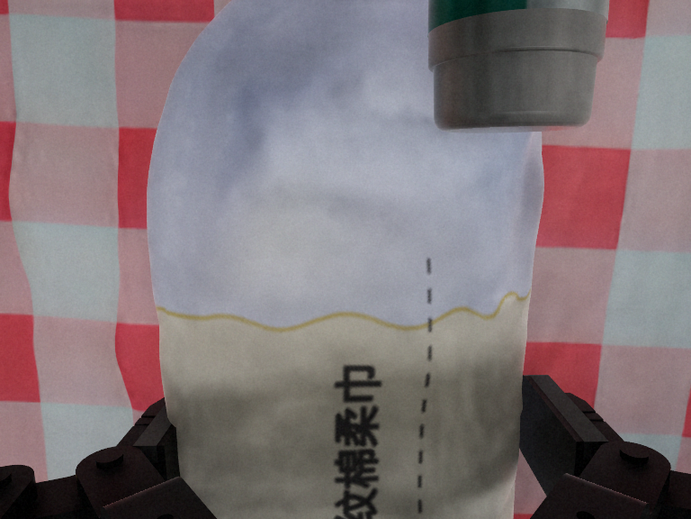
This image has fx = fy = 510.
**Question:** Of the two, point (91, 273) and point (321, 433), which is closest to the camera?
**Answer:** point (321, 433)

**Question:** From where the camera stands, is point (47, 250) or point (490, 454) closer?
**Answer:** point (490, 454)

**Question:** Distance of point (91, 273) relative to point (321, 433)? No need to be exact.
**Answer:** 0.15 m

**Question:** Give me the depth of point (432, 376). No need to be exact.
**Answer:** 0.11 m

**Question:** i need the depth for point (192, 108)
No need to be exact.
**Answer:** 0.10 m

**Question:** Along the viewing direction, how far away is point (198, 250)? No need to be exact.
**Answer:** 0.10 m

